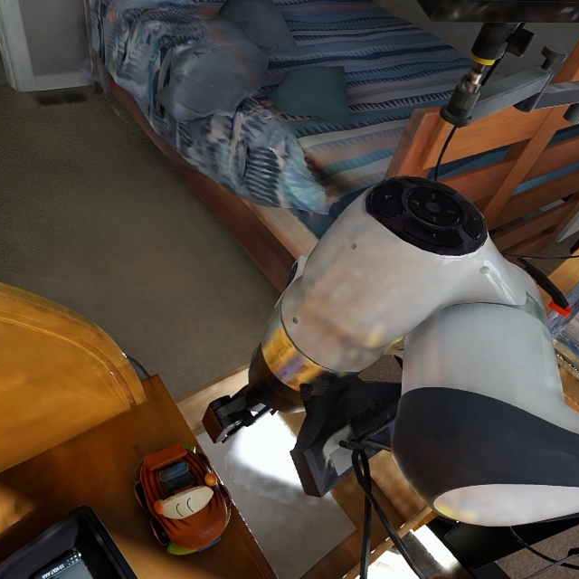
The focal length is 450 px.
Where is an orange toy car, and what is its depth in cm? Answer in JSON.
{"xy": [163, 486], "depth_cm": 51.4}
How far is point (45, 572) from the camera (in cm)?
46.1
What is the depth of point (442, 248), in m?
0.243
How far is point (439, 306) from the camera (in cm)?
28.8
